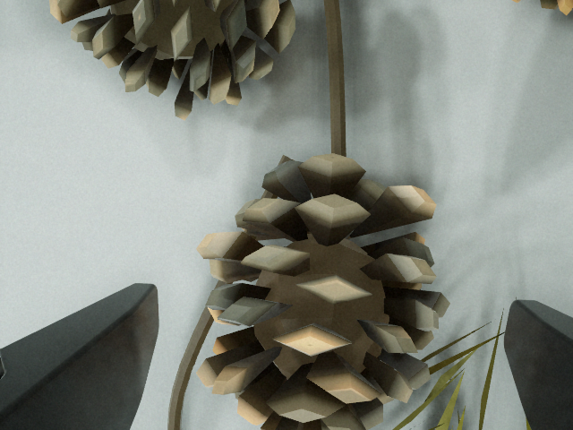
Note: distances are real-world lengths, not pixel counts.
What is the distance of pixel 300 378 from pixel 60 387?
3.7 centimetres

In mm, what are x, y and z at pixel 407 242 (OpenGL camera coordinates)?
(21, -5, -100)

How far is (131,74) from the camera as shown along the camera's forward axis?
0.105 m

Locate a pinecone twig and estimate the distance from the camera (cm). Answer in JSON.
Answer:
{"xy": [344, 334], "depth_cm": 9.5}

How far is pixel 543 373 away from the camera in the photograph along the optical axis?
0.093m

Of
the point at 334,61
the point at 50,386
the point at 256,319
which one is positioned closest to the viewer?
the point at 50,386

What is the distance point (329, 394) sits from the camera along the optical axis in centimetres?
8.8

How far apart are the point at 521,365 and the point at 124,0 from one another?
0.312ft

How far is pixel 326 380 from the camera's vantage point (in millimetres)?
85

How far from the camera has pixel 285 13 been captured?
109 millimetres

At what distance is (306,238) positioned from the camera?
0.350 feet

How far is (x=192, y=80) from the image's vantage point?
0.346ft

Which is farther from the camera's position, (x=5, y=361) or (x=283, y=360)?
(x=283, y=360)

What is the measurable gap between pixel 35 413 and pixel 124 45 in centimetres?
7.2

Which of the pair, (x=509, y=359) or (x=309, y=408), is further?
(x=509, y=359)

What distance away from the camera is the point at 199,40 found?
0.109 metres

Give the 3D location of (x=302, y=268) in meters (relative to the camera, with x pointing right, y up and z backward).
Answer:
(0.003, -0.009, -0.096)
